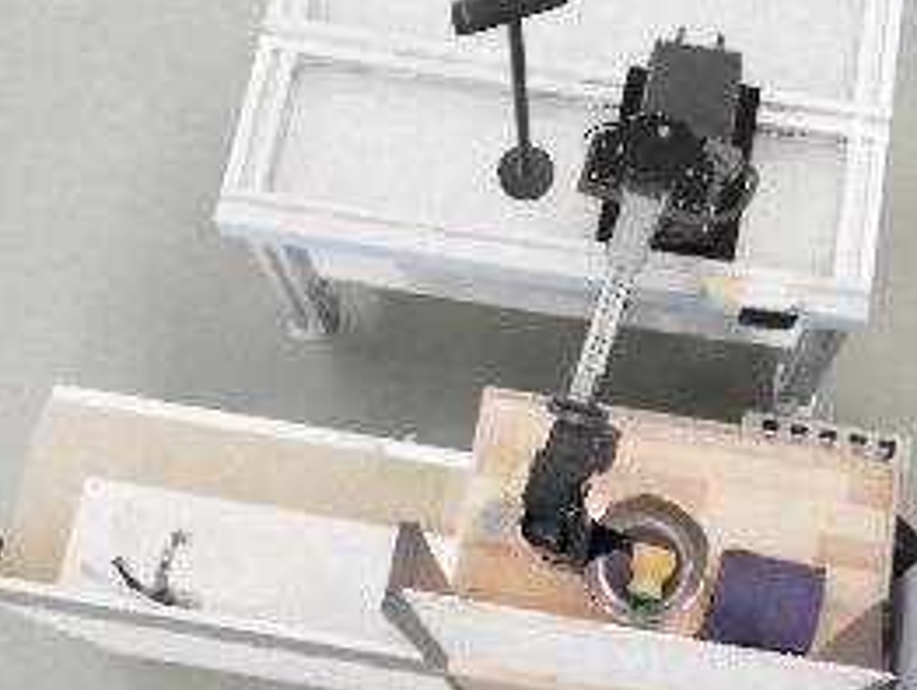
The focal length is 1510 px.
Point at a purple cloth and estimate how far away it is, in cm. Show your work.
Position in the image: (775, 586)
Edge pixels: (712, 592), (818, 618)
Size in the image = √((818 - 712)² + (618 - 592)²) = 109 px
Real size ≈ 10.0 cm
Distance from the camera = focal length · real size / size in the image = 1510 · 10.0 / 109 = 138.5 cm
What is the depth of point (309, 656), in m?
1.467
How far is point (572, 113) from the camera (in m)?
1.602
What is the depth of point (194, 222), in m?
2.063
